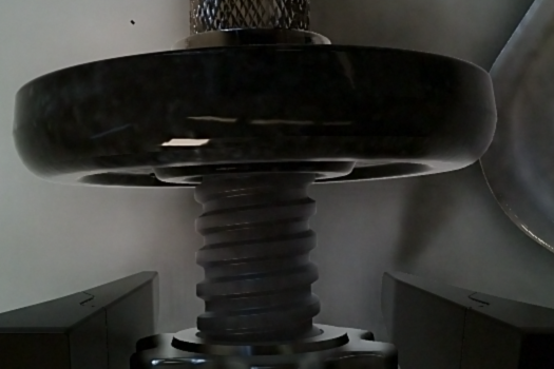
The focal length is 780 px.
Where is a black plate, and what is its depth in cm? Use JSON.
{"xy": [122, 103], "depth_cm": 11.7}
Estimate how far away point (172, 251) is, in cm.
20.9
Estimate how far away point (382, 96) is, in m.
0.116
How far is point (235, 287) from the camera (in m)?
0.144
